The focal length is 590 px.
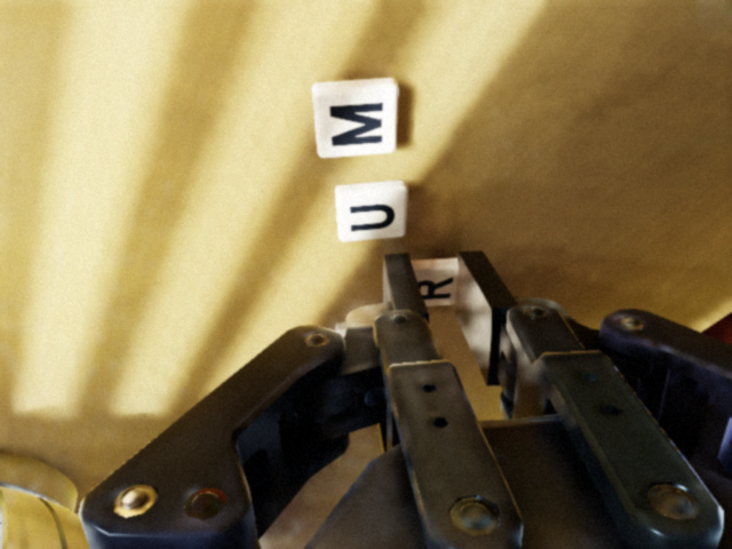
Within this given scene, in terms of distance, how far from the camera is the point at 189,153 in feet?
0.46

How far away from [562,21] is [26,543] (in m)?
0.23

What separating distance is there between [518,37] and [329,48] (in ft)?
0.13

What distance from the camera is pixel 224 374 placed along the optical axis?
22.1 centimetres

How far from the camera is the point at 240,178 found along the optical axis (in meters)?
0.15

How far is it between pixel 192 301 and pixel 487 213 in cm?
9.3

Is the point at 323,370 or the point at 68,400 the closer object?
the point at 323,370

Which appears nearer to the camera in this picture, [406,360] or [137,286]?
[406,360]

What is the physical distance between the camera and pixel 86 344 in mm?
196

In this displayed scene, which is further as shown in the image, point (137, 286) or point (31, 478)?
point (31, 478)

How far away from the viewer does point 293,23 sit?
11.8cm

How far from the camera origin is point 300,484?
0.12 meters

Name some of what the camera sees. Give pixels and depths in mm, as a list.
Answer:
- small letter tile [364,217]: 158 mm

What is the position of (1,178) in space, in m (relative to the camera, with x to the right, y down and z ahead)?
(-0.086, -0.023, 0.140)

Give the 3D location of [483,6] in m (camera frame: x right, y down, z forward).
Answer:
(0.024, -0.054, 0.120)

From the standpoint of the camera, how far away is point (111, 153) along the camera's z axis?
13.8cm

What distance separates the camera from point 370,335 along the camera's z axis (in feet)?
0.43

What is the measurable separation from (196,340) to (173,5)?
117 mm
